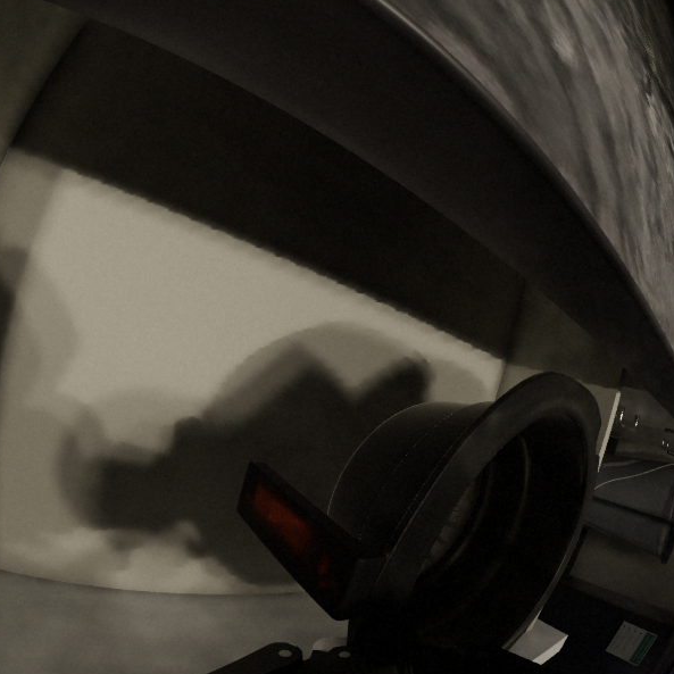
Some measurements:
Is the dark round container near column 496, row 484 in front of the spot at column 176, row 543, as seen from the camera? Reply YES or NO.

NO.

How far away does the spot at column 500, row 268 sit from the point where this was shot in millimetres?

344 mm.

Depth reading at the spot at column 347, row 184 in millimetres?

251 mm.

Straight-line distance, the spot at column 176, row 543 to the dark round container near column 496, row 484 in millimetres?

212 mm.

